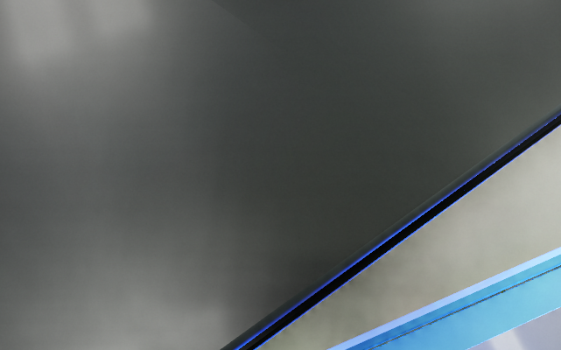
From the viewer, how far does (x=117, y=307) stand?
3.34 inches

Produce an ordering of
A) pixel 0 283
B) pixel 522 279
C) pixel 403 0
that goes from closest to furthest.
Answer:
pixel 0 283 < pixel 403 0 < pixel 522 279

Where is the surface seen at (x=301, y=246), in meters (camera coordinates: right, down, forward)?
(0.004, 0.013, 0.090)

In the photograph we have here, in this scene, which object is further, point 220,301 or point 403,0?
point 403,0

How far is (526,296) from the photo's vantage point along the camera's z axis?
0.23 metres

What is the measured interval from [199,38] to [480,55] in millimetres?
58

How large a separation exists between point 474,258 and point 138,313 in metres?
0.12

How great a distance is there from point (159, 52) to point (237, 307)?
0.05 m

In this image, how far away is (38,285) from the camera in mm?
85

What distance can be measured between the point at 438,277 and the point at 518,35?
0.08 m

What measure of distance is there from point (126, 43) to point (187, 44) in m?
0.01

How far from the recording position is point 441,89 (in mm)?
103

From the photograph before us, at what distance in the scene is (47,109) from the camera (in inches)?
3.83

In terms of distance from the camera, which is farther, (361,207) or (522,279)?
(522,279)

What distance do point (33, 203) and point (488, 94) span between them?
0.09m

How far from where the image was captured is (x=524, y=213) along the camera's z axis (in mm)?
170

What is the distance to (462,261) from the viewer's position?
0.533ft

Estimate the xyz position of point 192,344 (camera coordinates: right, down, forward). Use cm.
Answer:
(-1.5, 2.9, 8.3)

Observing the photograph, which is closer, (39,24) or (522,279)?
(39,24)

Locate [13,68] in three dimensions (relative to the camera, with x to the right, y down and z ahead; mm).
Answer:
(-52, -21, 100)

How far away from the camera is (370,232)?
92 mm

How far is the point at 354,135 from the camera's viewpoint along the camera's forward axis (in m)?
0.10

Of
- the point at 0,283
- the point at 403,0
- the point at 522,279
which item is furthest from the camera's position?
the point at 522,279
